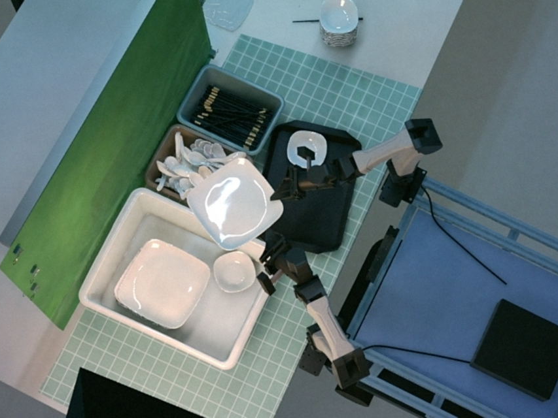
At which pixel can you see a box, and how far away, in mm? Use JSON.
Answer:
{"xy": [521, 334], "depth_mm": 3469}

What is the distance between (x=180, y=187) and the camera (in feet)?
11.552

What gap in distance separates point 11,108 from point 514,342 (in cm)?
180.2

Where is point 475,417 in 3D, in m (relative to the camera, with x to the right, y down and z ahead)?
(0.697, 0.740, 3.924)

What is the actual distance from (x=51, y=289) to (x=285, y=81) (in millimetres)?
1090

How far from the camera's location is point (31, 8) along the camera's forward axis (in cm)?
377.7

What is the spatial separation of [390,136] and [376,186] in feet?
0.600

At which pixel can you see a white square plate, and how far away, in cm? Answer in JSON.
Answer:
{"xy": [248, 205], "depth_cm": 337.2}

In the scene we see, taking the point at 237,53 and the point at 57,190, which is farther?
the point at 237,53

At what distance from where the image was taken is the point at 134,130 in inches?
127.27

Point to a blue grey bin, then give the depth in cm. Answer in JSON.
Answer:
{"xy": [247, 90], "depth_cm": 365.0}

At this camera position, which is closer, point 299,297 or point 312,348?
point 299,297

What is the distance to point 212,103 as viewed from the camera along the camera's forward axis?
3.678 meters

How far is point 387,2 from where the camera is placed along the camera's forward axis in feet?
12.509

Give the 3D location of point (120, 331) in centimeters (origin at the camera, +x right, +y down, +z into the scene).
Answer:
(-49.8, 38.4, 347.9)

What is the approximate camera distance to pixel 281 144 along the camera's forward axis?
3656mm

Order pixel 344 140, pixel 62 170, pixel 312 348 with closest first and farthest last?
pixel 62 170, pixel 312 348, pixel 344 140

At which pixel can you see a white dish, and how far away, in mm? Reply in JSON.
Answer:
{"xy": [226, 272], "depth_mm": 3518}

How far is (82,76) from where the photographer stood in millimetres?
3712

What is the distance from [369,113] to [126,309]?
3.373ft

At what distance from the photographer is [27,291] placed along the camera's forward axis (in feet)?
9.716
